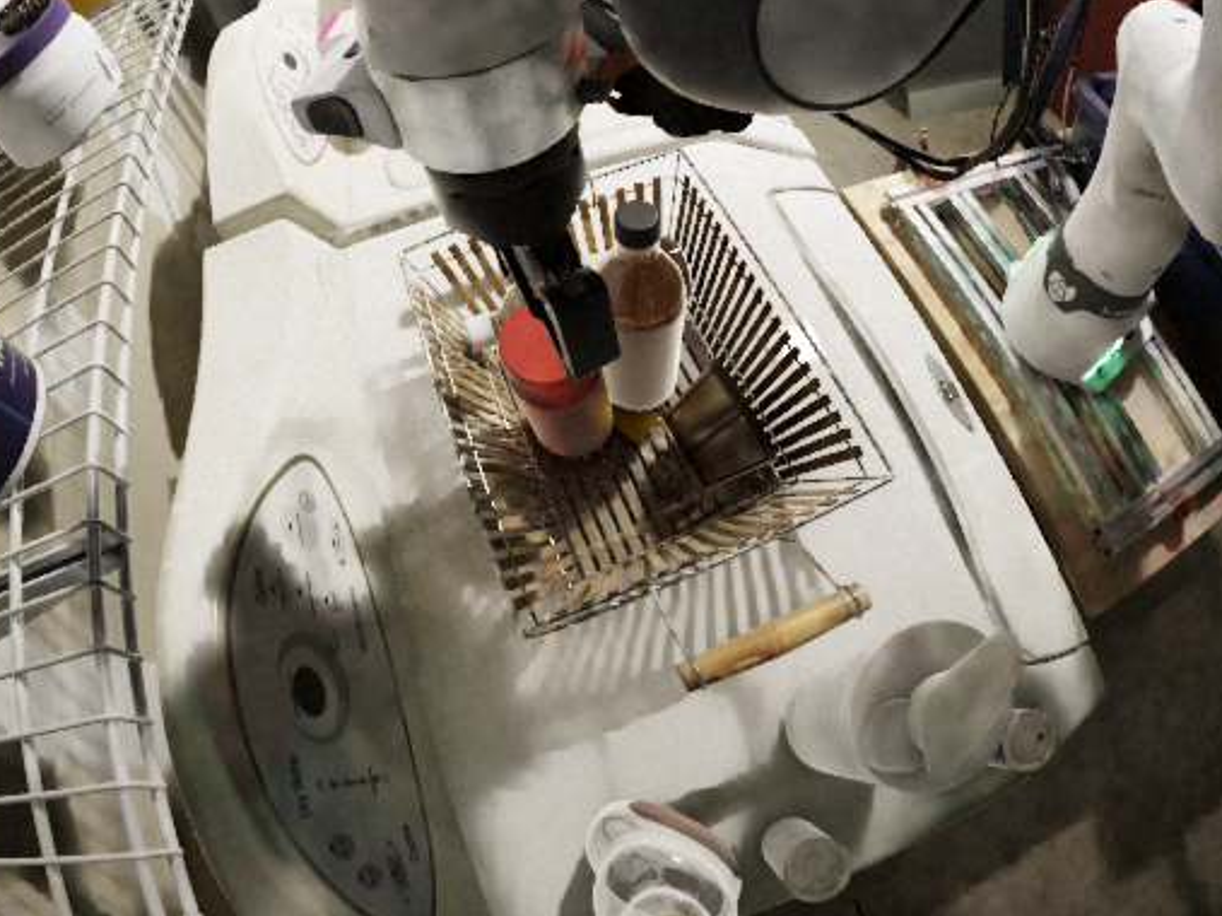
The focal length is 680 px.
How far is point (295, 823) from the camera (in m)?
0.298
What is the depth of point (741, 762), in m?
0.415
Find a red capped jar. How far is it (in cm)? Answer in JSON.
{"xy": [553, 427], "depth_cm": 47.2}
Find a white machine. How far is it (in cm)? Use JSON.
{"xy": [808, 218], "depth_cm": 67.8}
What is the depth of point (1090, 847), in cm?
97.2
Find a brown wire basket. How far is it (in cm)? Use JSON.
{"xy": [827, 611], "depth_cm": 33.9}
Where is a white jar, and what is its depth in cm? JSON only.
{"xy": [66, 87], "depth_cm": 29.3}
